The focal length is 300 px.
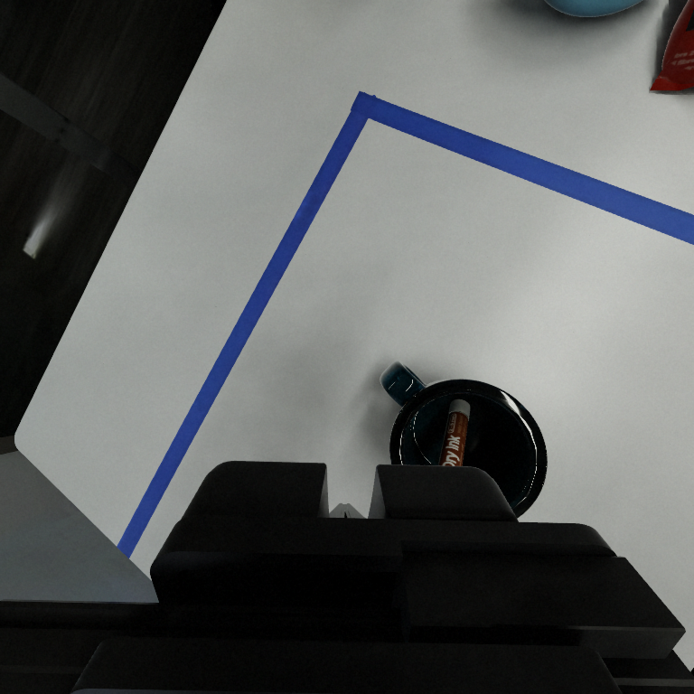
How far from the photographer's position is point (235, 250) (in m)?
0.367

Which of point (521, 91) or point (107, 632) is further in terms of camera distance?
point (521, 91)

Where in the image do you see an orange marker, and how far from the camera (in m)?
[454,443], 0.236 m

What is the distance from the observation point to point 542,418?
0.919 ft

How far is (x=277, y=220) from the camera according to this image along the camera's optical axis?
0.356 metres

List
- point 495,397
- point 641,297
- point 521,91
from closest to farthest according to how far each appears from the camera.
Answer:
point 495,397
point 641,297
point 521,91

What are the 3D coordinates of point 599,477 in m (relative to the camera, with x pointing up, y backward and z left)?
(-0.117, -0.267, -0.226)

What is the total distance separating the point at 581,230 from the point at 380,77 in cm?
27.1

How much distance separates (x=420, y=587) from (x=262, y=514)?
0.073 ft

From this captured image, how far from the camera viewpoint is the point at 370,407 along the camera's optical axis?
31.9 cm

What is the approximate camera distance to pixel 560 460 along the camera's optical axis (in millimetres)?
275

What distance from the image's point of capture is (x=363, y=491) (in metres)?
0.315

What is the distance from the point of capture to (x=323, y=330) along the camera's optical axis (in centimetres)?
33.5

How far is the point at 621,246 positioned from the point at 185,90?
1.778 ft

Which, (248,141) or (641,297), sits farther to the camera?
(248,141)

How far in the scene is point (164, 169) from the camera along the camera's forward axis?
15.71 inches

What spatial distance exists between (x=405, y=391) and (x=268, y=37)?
46.5cm

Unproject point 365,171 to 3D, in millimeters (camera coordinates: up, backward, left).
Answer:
(196, -333, -21)
